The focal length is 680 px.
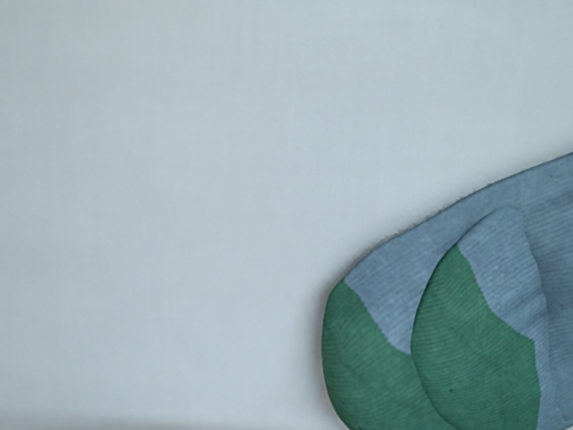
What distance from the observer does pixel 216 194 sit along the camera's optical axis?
8.68 inches

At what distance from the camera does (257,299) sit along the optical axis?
23.2 centimetres

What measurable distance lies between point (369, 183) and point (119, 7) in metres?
0.092

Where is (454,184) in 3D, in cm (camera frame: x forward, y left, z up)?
(21.3, -5.3, 0.9)

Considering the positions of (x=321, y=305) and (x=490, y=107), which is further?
(x=321, y=305)

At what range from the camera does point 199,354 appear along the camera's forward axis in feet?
0.792

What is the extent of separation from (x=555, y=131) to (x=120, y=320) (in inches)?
6.21

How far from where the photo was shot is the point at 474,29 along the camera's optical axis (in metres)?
0.197

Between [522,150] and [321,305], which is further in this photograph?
[321,305]

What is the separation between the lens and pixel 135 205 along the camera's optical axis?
0.735ft

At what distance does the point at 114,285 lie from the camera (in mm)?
235

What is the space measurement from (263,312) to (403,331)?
51 mm

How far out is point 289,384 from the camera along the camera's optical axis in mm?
243

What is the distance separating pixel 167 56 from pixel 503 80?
101 millimetres

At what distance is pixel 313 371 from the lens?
240 mm

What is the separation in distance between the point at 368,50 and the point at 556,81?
57 millimetres

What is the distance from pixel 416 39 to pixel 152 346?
0.451 ft

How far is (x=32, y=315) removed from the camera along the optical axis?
0.241 metres

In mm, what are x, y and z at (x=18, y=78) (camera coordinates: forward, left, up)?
(213, 82, 42)

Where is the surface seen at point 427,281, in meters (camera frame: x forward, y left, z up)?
(0.211, -0.044, -0.021)
